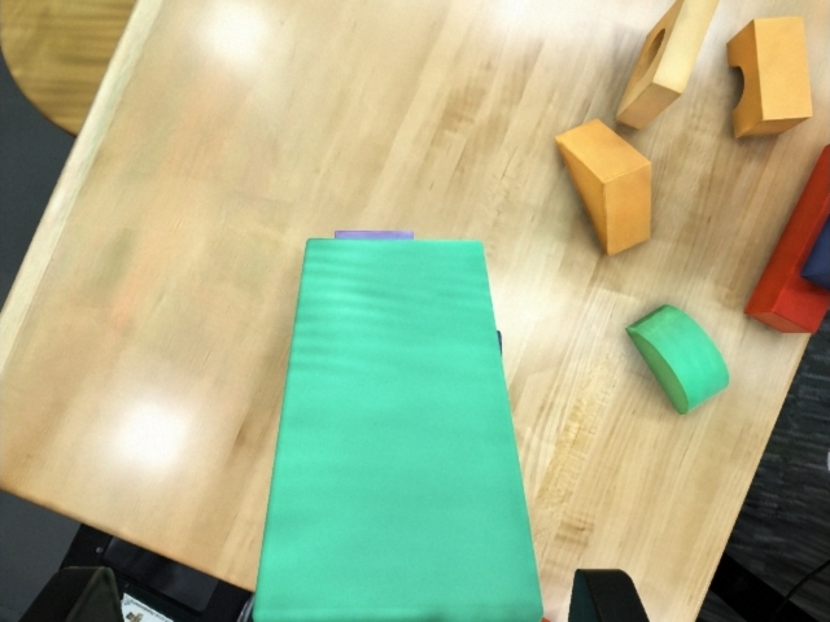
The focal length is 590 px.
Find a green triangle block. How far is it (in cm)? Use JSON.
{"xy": [381, 373], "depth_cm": 9.9}
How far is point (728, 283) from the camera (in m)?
0.472
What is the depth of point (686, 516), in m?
0.470
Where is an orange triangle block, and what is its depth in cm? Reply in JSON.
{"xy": [616, 163], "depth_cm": 42.8}
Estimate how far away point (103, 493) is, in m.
0.461
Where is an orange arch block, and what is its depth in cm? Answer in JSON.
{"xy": [770, 100], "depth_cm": 43.4}
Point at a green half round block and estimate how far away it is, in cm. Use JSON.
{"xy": [680, 359], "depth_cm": 43.0}
